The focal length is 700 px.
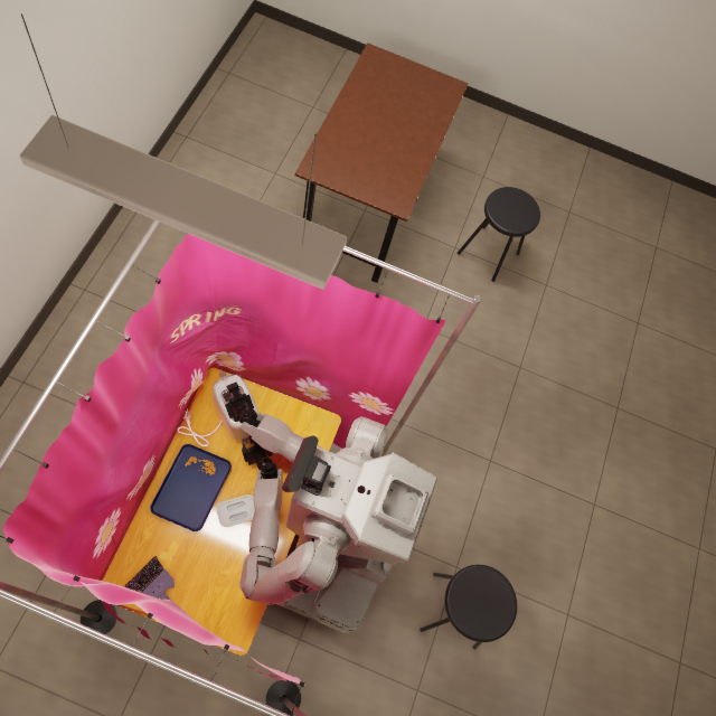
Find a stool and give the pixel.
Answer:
(492, 603)

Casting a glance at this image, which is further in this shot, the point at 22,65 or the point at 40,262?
the point at 40,262

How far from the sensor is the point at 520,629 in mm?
3460

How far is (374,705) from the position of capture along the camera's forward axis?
10.614 feet

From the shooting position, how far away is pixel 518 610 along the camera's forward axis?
3.496 m

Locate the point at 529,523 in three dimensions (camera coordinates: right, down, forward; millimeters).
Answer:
(898, 863, 3682)

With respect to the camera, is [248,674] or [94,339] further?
[94,339]

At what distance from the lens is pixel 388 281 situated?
13.627ft

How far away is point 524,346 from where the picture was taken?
4.103 meters

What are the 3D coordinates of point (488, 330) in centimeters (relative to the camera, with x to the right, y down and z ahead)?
(76.1, -16.0, 411.2)

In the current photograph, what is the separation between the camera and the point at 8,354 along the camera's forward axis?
355.1cm

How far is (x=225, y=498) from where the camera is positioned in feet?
9.126

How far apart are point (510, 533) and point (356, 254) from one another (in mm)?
2169

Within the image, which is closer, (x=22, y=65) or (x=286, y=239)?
(x=286, y=239)

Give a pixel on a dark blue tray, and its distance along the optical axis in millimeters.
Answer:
[191, 489], 2775 millimeters

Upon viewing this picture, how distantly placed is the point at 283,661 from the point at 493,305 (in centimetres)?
226.4

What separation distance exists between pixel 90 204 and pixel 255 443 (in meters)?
1.836

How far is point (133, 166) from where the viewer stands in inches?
50.76

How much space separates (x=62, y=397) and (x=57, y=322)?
0.433m

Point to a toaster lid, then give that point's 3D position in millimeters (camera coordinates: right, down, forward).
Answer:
[229,510], at (-501, 597, 2755)
